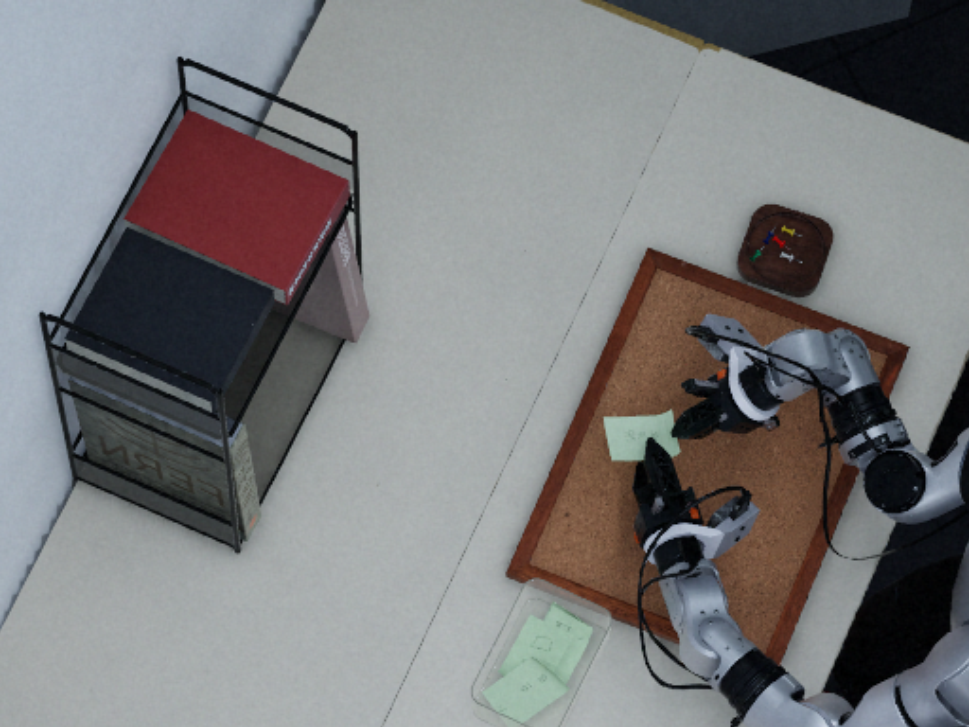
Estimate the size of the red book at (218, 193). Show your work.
Physical size ≈ 18.6 cm
Edges: (155, 162), (321, 245)
Size in the image = √((321 - 155)² + (245 - 162)²) = 186 px
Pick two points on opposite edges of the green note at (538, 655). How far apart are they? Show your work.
Physical size ≈ 5.1 cm
Edges: (515, 642), (557, 666)
Size in the image = √((557 - 515)² + (666 - 642)²) = 48 px
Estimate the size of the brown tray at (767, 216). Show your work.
Physical size ≈ 9.1 cm
Edges: (743, 236), (825, 263)
Size in the image = √((825 - 743)² + (263 - 236)²) = 86 px
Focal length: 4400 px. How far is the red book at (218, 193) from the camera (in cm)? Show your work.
Depth = focal length · physical size / size in the image = 4400 · 18.6 / 186 = 440.0 cm
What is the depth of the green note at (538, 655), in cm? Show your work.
Depth = focal length · physical size / size in the image = 4400 · 5.1 / 48 = 467.5 cm
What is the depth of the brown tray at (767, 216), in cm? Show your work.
Depth = focal length · physical size / size in the image = 4400 · 9.1 / 86 = 465.6 cm
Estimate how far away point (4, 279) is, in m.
4.05
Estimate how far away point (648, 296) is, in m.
4.67
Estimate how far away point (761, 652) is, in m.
4.37
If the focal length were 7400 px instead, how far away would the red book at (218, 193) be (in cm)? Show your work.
Depth = focal length · physical size / size in the image = 7400 · 18.6 / 186 = 740.0 cm
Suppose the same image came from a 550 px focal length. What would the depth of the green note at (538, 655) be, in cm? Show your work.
Depth = focal length · physical size / size in the image = 550 · 5.1 / 48 = 58.4 cm
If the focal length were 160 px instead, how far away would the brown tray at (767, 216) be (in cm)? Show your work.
Depth = focal length · physical size / size in the image = 160 · 9.1 / 86 = 16.9 cm
